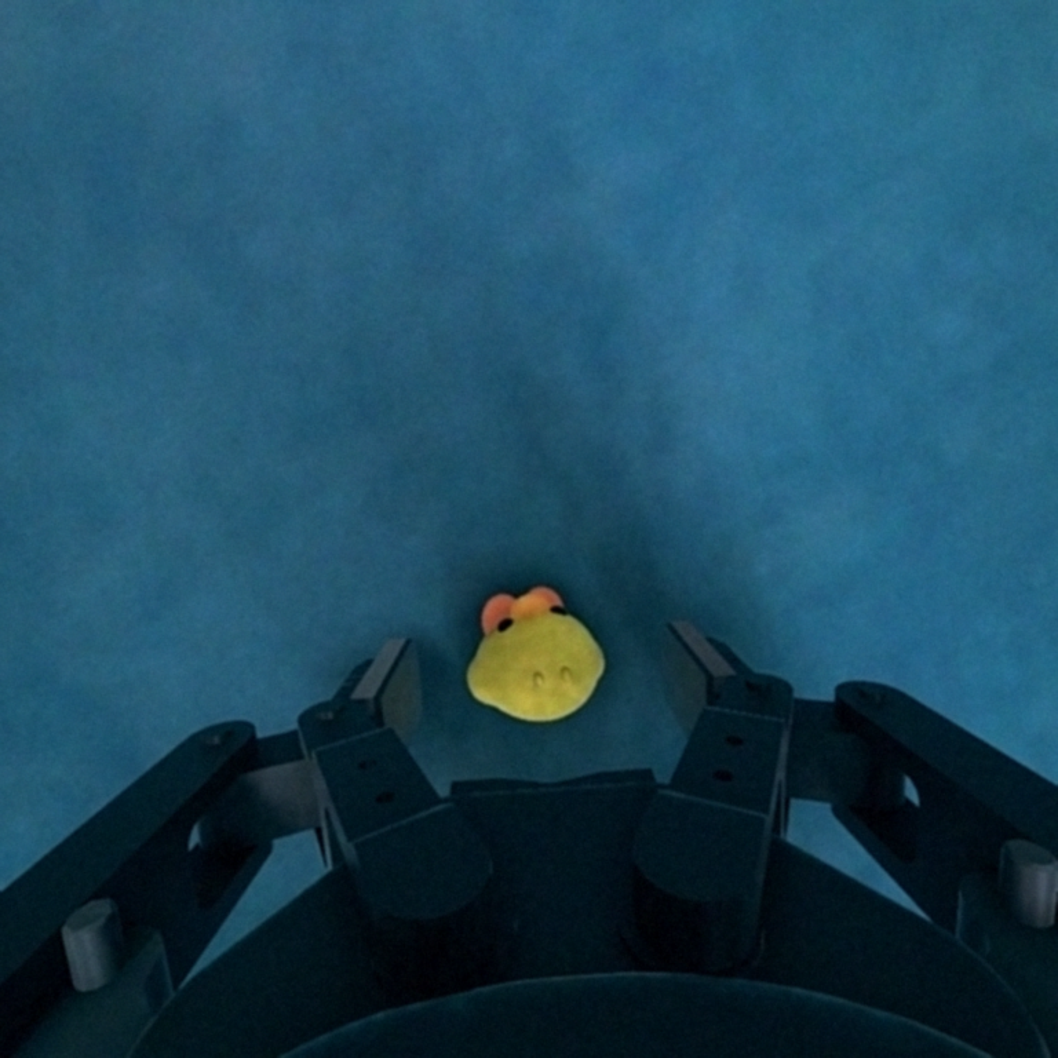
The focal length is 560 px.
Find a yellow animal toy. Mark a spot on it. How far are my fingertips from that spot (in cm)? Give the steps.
Where the fingertips would meet: pixel (540, 665), depth ≈ 15.3 cm
Yellow animal toy: pixel (524, 634), depth ≈ 14.3 cm
Forward = object depth − fingertip depth = 14.3 − 15.3 = -1.0 cm
Right of the fingertips ≈ -0.4 cm
Down from the fingertips ≈ -1.0 cm
Distance = √(forward² + right² + down²) = √((-1.0)² + (-0.4)² + (-1.0)²) = 1.5 cm
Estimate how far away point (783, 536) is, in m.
0.163
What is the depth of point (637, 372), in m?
0.154
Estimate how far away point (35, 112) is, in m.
0.141
